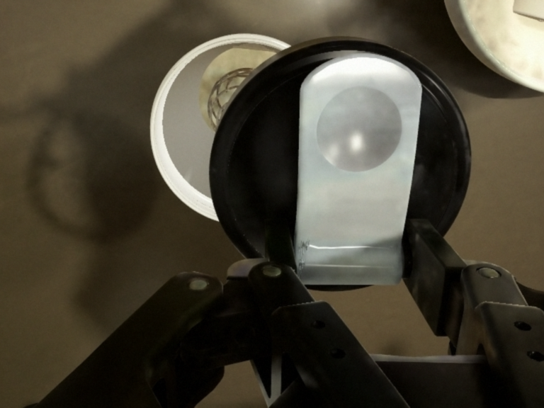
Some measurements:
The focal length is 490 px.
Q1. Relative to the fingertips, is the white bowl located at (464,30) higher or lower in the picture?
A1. Higher

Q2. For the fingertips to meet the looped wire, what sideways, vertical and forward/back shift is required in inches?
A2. Left 1.5 inches, up 1.8 inches and forward 6.4 inches

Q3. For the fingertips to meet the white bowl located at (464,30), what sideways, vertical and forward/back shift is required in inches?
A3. Right 3.4 inches, up 2.7 inches and forward 5.4 inches

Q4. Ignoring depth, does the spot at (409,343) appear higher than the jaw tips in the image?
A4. No

